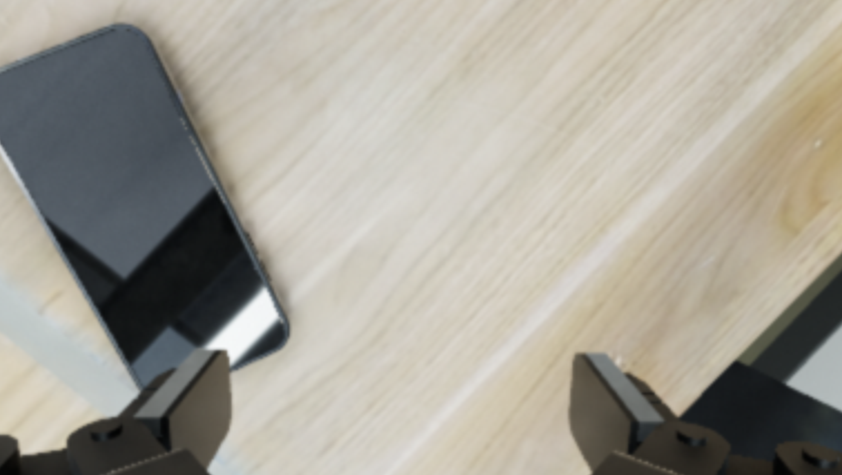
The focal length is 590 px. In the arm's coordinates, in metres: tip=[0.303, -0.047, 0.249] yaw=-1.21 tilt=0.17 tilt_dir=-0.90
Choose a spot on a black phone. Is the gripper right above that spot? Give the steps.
Black phone: pixel (128, 257)
Spot straight below the gripper: (354, 264)
Error right in the image ≈ -0.105 m
Error up in the image ≈ 0.008 m
Image right, in the arm's axes = (cos(yaw), sin(yaw)) = (cos(-1.21), sin(-1.21)) = (0.353, -0.936)
Image up, in the arm's axes = (-sin(yaw), cos(yaw)) = (0.936, 0.353)
Move = error right × image right + error up × image up = -0.105 × (0.353, -0.936) + 0.008 × (0.936, 0.353) = (-0.030, 0.101) m
Target = tip + move = (0.303, -0.047) + (-0.030, 0.101) = (0.273, 0.054) m
Distance to move = √((-0.030)² + 0.101²) = 0.105 m
Lined up (within 0.02 m)? 0.105 ≥ 0.02, so no
